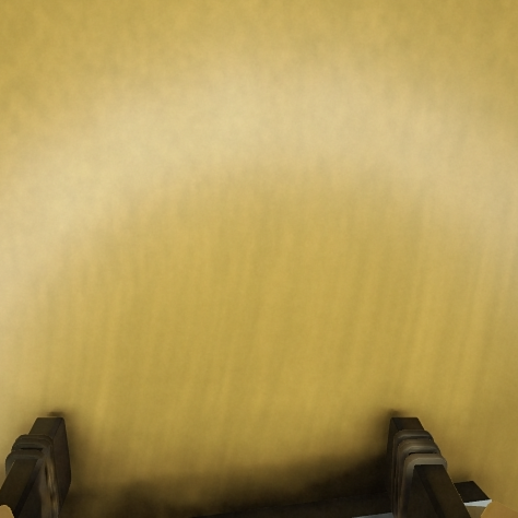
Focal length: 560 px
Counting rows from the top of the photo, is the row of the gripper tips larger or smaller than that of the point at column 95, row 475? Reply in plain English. The row number is smaller for the gripper tips.
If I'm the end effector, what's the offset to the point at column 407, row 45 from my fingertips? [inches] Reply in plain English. 1.8 inches right, 4.0 inches up and 0.7 inches forward, relative to the hand.
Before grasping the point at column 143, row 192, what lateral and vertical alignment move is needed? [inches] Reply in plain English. It needs 0.8 inches left and 2.5 inches up.
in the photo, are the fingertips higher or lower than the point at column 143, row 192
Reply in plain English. In the photo, the fingertips appear lower than the point at column 143, row 192.
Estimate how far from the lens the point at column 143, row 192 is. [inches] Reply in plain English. I'd say 5.7 inches.
